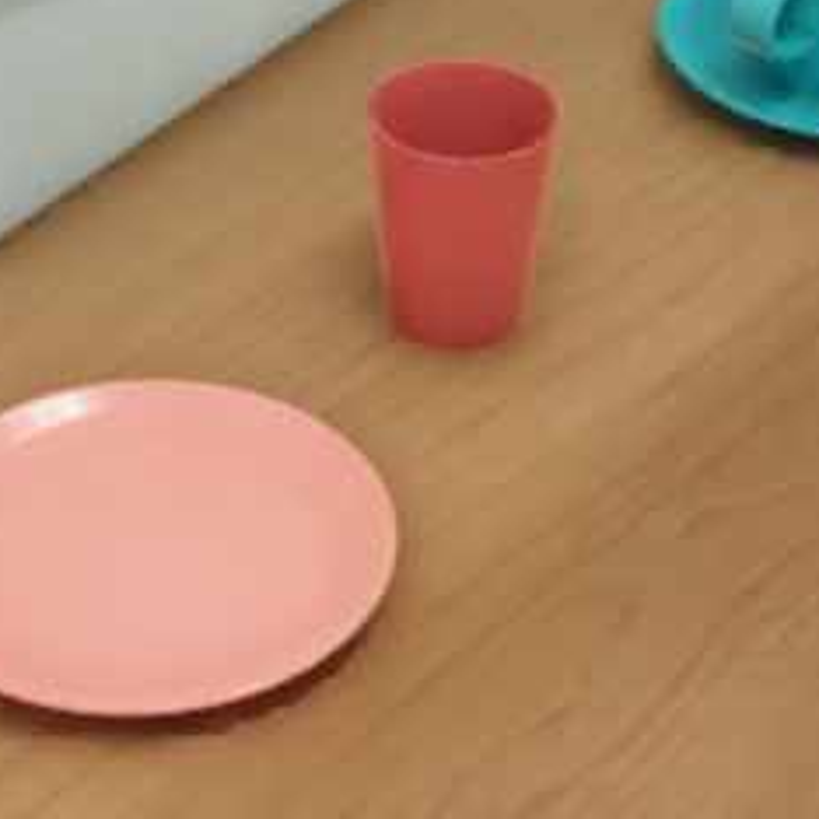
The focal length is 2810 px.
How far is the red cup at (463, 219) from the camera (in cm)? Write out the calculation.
Actual span ≈ 6.4 cm
Edges: (463, 60), (463, 349)
Span in pixels = 349 - 60 = 289 px
Distance = focal length * actual span / span in pixels = 2810 * 6.4 / 289 = 62.2 cm
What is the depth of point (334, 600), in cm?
54.3
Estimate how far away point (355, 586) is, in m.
0.544
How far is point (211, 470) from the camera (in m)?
0.577
